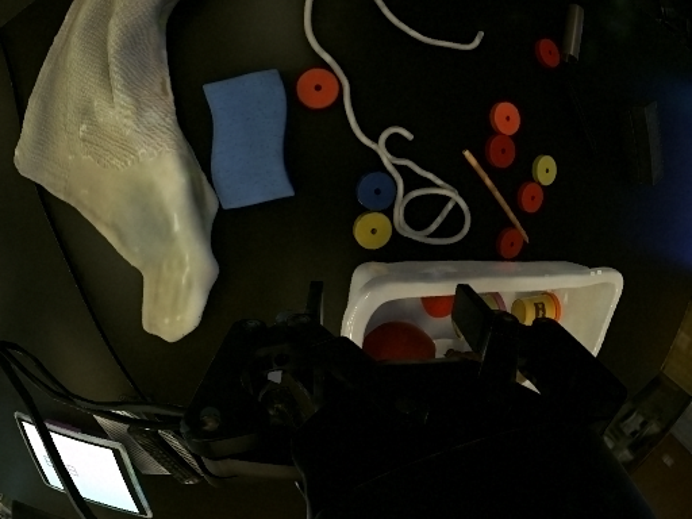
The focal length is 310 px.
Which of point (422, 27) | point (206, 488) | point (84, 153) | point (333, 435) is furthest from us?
point (206, 488)

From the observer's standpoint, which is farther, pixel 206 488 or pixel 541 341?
pixel 206 488

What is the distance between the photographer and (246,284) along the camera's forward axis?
29.5 centimetres

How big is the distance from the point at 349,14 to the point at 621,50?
452 mm

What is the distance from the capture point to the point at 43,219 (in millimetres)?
221

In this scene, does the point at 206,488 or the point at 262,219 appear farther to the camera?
the point at 206,488

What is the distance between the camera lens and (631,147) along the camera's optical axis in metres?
0.301

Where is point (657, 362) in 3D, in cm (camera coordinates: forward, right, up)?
(71.1, 124.6, -41.4)

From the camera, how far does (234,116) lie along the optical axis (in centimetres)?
21.8

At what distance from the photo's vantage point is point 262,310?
0.308 meters

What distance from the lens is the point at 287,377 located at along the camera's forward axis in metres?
0.347

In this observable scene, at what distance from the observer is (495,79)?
10.25 inches

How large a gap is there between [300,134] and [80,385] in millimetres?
461

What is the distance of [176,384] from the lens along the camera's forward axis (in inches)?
12.78

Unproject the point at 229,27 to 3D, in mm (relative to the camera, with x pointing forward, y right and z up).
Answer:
(203, -104, 206)

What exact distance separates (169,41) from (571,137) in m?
0.467

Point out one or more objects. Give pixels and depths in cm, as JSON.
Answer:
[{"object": "white cord", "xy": [419, 235], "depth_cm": 29.4}, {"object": "yellow disc", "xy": [548, 169], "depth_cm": 30.0}, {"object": "white towel", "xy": [116, 66], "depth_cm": 15.4}, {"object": "gray tube", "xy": [571, 23], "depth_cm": 22.5}, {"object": "blue sponge", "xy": [249, 170], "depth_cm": 23.7}]

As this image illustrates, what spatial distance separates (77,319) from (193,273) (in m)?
0.216
